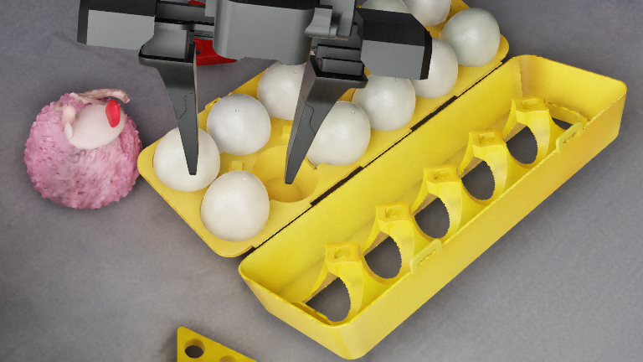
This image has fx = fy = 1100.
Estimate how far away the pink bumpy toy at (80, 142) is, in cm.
67.7
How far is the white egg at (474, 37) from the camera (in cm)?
75.9
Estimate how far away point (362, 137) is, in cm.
68.7
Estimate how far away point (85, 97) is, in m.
0.66
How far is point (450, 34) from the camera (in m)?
0.75
